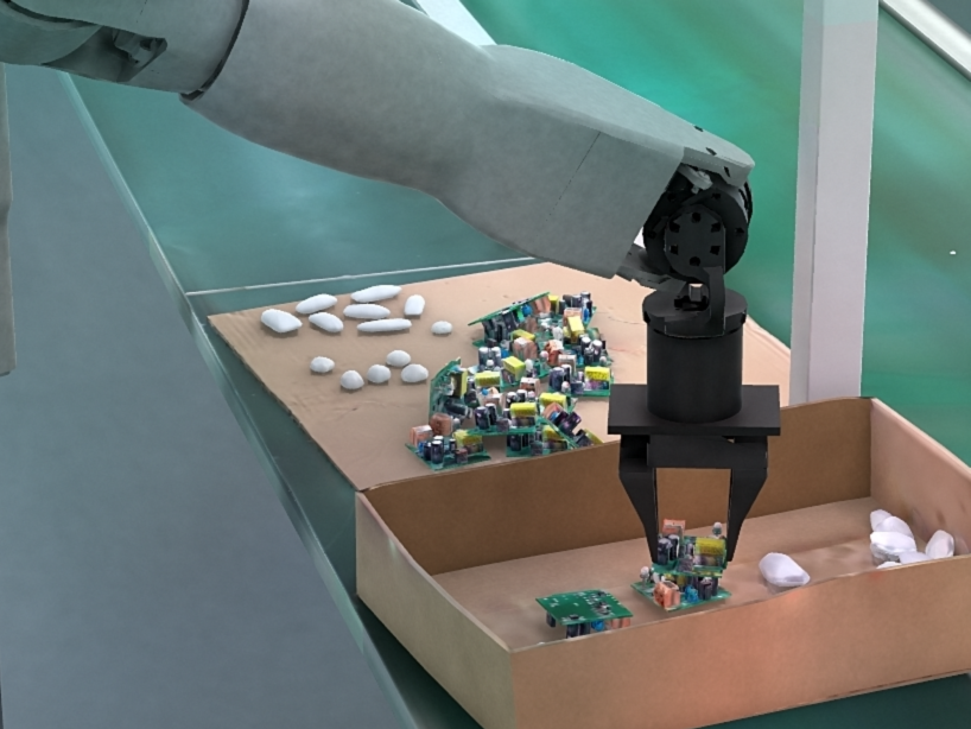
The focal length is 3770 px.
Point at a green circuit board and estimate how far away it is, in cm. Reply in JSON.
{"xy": [680, 557], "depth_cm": 229.8}
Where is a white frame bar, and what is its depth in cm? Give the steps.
Location: (831, 293)
Edges: (796, 201), (868, 204)
Size in the image = √((868 − 796)² + (204 − 201)²) = 72 px
Actual size ≈ 5.0 cm
Distance from the camera = focal length × actual size ÷ size in the image = 3770 × 5.0 ÷ 72 = 261.8 cm
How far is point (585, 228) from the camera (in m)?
2.151
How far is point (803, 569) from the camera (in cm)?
243.0
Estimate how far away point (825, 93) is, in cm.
245.2
